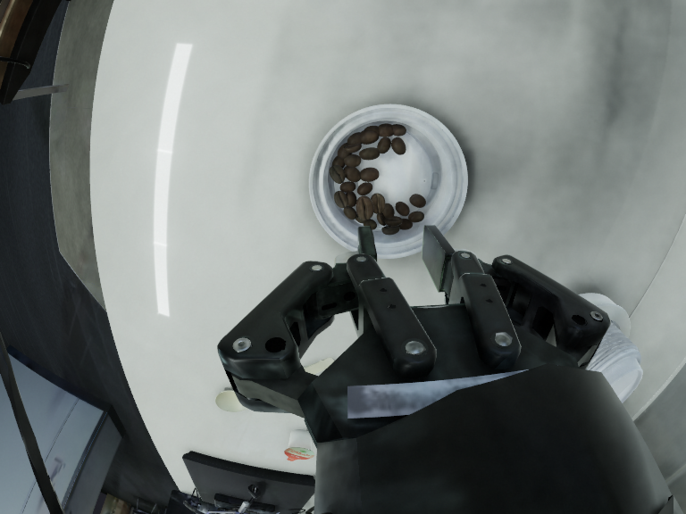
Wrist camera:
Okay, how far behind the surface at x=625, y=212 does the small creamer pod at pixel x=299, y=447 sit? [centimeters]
10.1 centimeters

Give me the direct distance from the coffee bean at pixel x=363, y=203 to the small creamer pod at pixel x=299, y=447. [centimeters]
28.1 centimeters

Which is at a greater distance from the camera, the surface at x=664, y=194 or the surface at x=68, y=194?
The surface at x=68, y=194

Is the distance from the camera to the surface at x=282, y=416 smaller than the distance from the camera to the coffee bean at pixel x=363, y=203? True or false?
False

